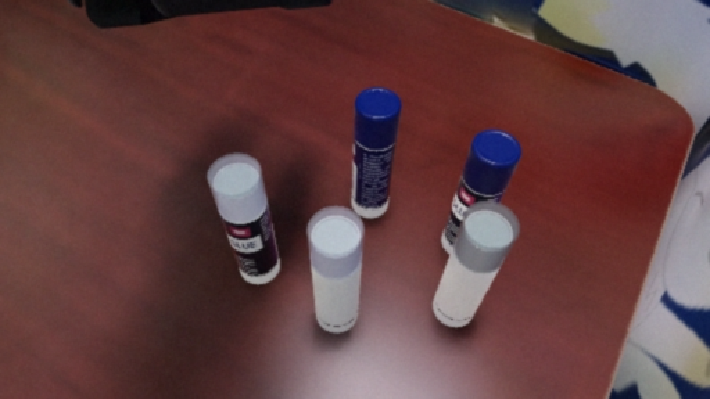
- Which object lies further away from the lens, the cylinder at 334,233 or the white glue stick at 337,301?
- The white glue stick.
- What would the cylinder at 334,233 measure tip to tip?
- Around 3.4 centimetres.
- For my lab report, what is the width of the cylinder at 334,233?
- Around 2.4 centimetres.
